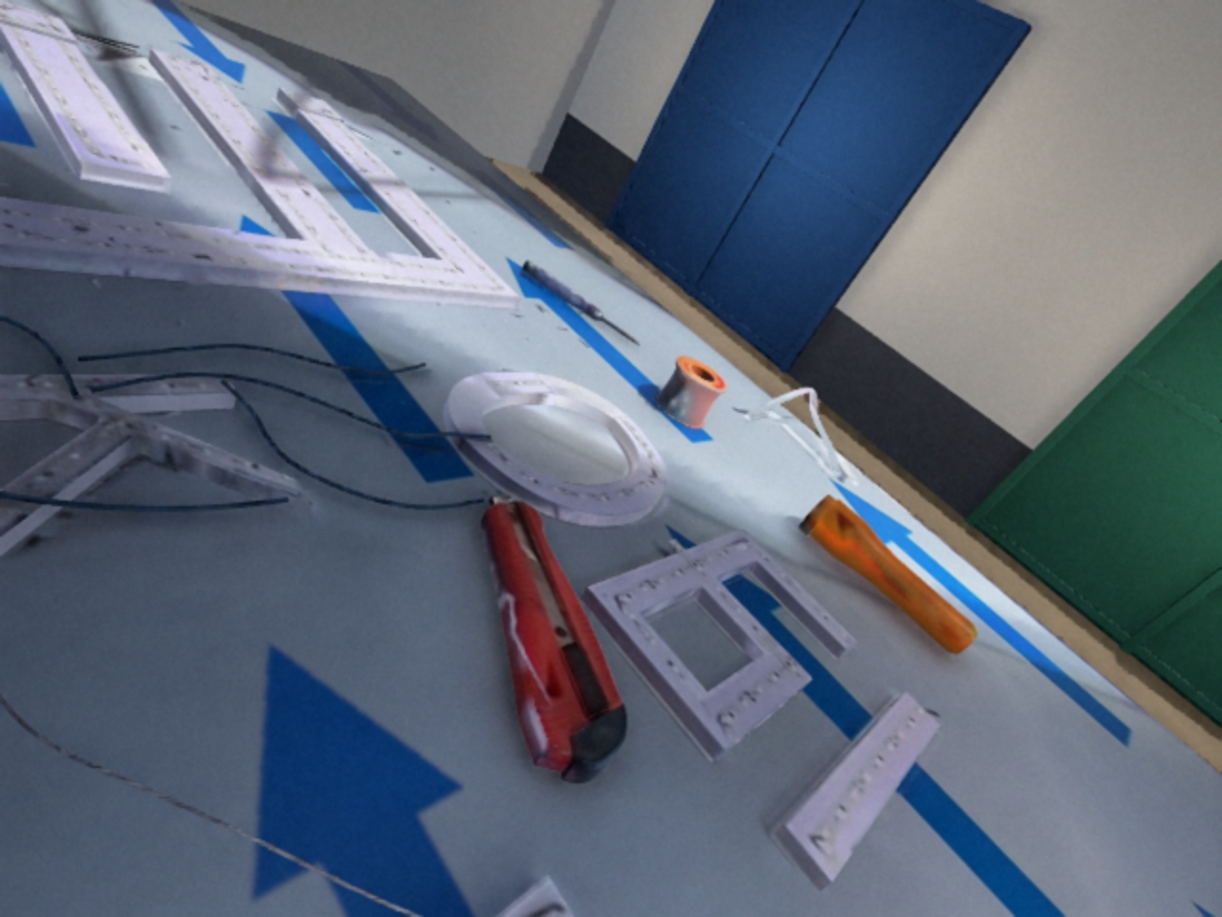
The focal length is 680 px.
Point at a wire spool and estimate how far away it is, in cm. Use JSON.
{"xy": [676, 394], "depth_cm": 53.6}
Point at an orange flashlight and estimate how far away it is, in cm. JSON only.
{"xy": [949, 629], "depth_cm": 44.2}
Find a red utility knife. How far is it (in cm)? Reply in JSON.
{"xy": [575, 740], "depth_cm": 24.7}
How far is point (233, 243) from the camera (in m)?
0.412
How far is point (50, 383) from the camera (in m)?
0.268
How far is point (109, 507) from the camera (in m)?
0.234
